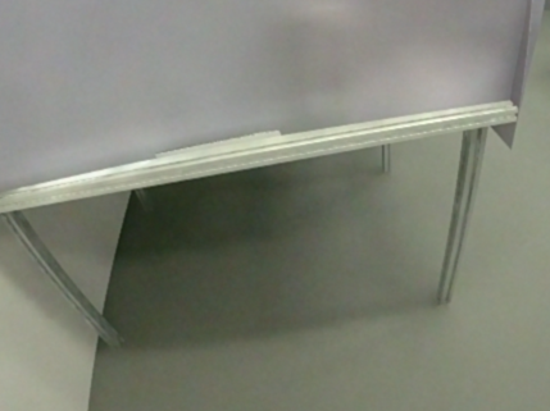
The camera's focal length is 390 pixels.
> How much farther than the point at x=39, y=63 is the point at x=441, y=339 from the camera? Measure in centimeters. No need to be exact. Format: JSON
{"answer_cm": 52}
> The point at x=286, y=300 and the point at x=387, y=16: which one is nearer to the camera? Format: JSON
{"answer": "point at x=387, y=16"}
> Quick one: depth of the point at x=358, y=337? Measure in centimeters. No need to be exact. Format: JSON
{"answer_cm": 114}
